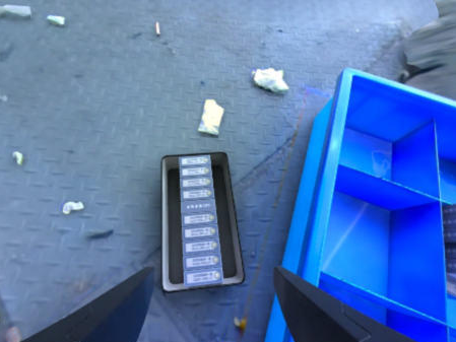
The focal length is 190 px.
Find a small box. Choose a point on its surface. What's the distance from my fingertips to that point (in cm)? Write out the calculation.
Where the fingertips would meet: at (214, 277), depth ~ 10.0 cm
Small box: at (207, 261), depth ~ 22.9 cm
Forward = object depth - fingertip depth = 22.9 - 10.0 = 12.9 cm
Right of the fingertips ~ -0.4 cm
Down from the fingertips ~ 5.5 cm
Total distance = sqrt(forward**2 + right**2 + down**2) = sqrt(12.9**2 + (-0.4)**2 + 5.5**2) = 14.0 cm
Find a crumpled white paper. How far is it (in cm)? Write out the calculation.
Pixel: (268, 77)
Opposite edges: (253, 80), (284, 80)
Size in the image = 284 - 253 = 31 px
True size ~ 6.0 cm
Distance from the camera = focal length * true size / size in the image = 190 * 6.0 / 31 = 36.8 cm
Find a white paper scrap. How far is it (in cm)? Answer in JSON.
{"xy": [207, 120], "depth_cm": 36.2}
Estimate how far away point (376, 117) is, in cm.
32.8
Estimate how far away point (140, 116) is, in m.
0.36
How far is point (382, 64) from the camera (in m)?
0.45
